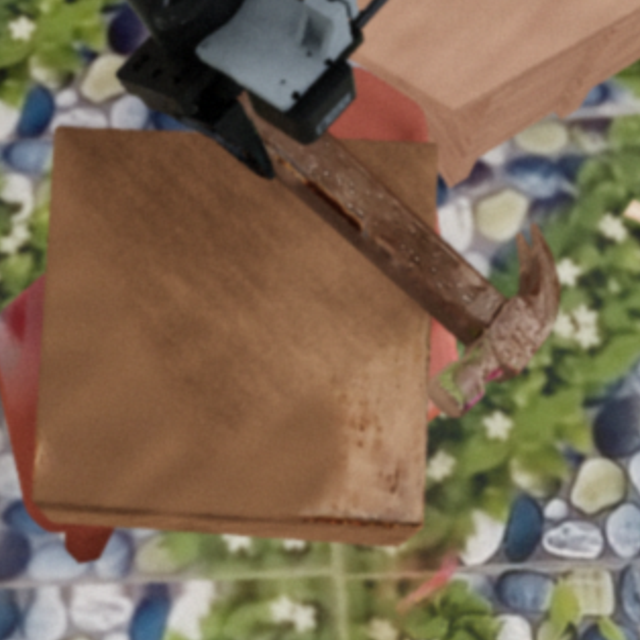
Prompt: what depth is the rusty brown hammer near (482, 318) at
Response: The rusty brown hammer near (482, 318) sits about 81 cm away.

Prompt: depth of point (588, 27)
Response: Looks like 107 cm.

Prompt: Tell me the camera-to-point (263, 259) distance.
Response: Somewhere near 85 cm.

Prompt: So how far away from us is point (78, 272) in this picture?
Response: Looks like 84 cm.

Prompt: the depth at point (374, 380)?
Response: I'd estimate 84 cm.

